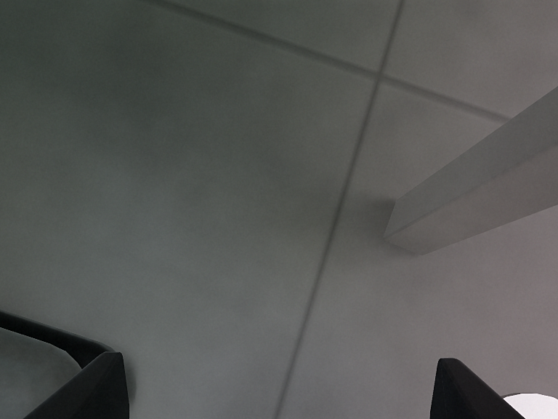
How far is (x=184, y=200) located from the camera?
0.633 metres

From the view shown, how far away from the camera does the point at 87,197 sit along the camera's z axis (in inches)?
24.59

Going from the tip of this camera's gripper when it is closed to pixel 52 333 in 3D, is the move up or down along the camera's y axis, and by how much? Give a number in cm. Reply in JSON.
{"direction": "down", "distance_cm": 6.0}

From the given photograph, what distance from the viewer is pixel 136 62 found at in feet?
2.133

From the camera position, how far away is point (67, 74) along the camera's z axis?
2.105 ft

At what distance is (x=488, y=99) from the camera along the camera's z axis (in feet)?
2.232

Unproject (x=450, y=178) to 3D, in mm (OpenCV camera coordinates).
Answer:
(117, -21, 493)

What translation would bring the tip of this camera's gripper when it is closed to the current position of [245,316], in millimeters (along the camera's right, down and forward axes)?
(-29, 64, 505)

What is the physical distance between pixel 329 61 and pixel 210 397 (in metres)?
0.319

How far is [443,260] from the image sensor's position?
2.127ft

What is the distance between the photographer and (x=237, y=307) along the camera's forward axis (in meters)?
0.622

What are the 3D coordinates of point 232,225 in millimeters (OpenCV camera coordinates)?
(-41, 14, 634)

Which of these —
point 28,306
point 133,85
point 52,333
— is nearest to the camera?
point 52,333

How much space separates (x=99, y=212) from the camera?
0.623 m

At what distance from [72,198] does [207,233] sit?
0.393 feet

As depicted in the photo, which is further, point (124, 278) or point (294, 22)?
point (294, 22)

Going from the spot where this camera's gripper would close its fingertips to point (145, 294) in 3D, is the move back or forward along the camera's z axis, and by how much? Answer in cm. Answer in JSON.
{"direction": "forward", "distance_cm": 50.0}

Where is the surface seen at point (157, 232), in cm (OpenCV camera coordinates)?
(-10.5, 2.0, 62.6)

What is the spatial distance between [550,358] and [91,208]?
424mm

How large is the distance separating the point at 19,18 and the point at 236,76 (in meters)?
0.200

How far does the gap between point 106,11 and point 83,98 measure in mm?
85

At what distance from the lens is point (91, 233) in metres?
0.620

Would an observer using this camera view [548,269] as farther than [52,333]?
Yes

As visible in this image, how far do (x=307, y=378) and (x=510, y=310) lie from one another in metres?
0.192

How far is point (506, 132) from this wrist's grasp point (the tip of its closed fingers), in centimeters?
32.8

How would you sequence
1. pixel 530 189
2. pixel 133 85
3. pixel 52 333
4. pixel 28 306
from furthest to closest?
1. pixel 133 85
2. pixel 28 306
3. pixel 52 333
4. pixel 530 189

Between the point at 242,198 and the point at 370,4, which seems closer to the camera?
the point at 242,198
